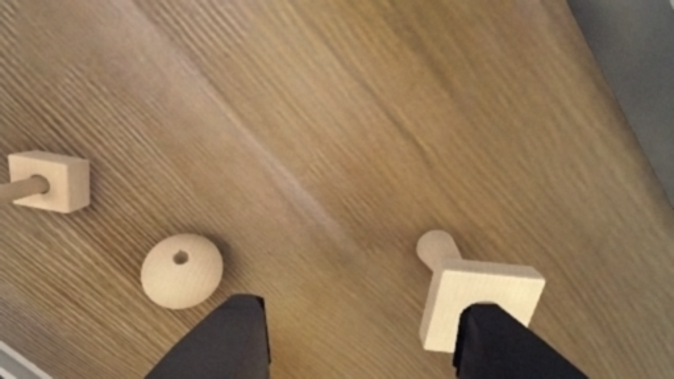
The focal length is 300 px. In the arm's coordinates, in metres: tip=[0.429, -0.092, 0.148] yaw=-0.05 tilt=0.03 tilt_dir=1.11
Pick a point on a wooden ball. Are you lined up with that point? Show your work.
Wooden ball: at (177, 257)
Going straight down, the gripper lands at: (345, 205)
Offset right in the image ≈ -0.090 m
Offset up in the image ≈ -0.020 m
Image right, in the arm's axes = (cos(yaw), sin(yaw)) = (cos(-0.05), sin(-0.05)) = (0.999, -0.050)
Image up, in the arm's axes = (-sin(yaw), cos(yaw)) = (0.050, 0.999)
Move = offset right * image right + offset up * image up = -0.090 * (0.999, -0.050) + (-0.020) * (0.050, 0.999) = (-0.091, -0.015) m
Target = tip + move = (0.429, -0.092) + (-0.091, -0.015) = (0.338, -0.107) m
Distance to move = sqrt((-0.091)^2 + (-0.015)^2) = 0.092 m
Lined up (within 0.02 m)? 0.092 >= 0.02, so no
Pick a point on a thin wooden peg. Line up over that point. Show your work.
Thin wooden peg: at (33, 184)
Going straight down, the gripper lands at: (345, 205)
Offset right in the image ≈ -0.162 m
Offset up in the image ≈ 0.019 m
Image right, in the arm's axes = (cos(yaw), sin(yaw)) = (cos(-0.05), sin(-0.05)) = (0.999, -0.050)
Image up, in the arm's axes = (-sin(yaw), cos(yaw)) = (0.050, 0.999)
Move = offset right * image right + offset up * image up = -0.162 * (0.999, -0.050) + 0.019 * (0.050, 0.999) = (-0.161, 0.027) m
Target = tip + move = (0.429, -0.092) + (-0.161, 0.027) = (0.268, -0.065) m
Distance to move = sqrt((-0.161)^2 + 0.027^2) = 0.163 m
Lined up before the move (within 0.02 m)? 0.163 >= 0.02, so no
